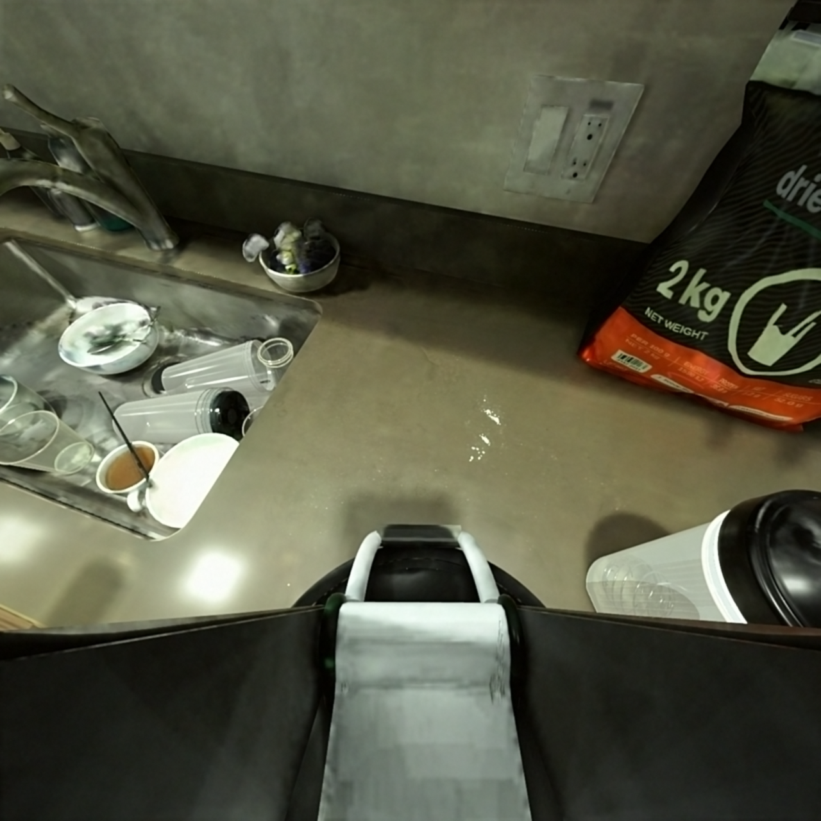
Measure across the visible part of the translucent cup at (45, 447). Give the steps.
Physical size ≈ 9.5 cm
Edges: (42, 470), (52, 412)
Size in the image = √((52 − 42)² + (470 − 412)²) = 59 px
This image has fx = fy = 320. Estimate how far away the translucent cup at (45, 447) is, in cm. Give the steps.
Depth = focal length × physical size / size in the image = 320 × 9.5 / 59 = 51.5 cm
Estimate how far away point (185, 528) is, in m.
0.355
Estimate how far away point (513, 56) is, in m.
0.349
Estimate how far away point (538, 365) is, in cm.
47.2
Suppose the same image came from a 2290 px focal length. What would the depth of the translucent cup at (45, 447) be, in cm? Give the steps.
Depth = focal length × physical size / size in the image = 2290 × 9.5 / 59 = 368.7 cm
